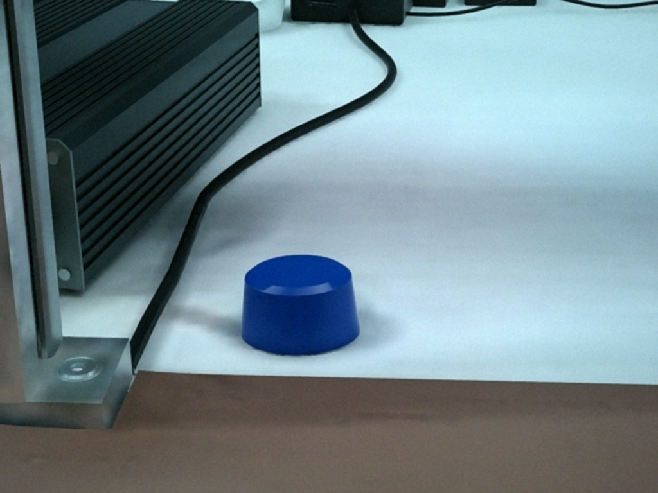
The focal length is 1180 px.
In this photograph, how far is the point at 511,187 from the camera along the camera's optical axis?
21.53 inches

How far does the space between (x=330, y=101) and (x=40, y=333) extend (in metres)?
0.356

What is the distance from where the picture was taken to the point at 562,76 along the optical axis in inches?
28.50

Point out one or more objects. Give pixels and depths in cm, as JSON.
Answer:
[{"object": "small blue cylinder", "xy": [318, 322], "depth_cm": 39.7}, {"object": "black cable", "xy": [464, 11], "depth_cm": 86.2}]

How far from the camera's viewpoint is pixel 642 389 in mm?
354

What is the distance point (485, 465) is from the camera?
31.9 cm

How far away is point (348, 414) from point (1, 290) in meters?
0.104

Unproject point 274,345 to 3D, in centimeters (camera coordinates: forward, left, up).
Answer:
(39.9, 1.8, -3.4)

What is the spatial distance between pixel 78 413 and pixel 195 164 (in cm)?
24.2

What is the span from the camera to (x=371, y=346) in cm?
40.5

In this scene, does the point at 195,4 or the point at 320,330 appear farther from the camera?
the point at 195,4

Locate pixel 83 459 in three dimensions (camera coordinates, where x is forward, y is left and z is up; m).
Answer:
(0.320, 0.067, -0.058)

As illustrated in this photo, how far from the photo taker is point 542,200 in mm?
531

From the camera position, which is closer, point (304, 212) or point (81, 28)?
point (304, 212)

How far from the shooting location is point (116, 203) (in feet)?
1.526

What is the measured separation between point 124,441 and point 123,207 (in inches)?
6.40

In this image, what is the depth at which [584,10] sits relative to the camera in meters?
0.895

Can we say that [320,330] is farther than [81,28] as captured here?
No
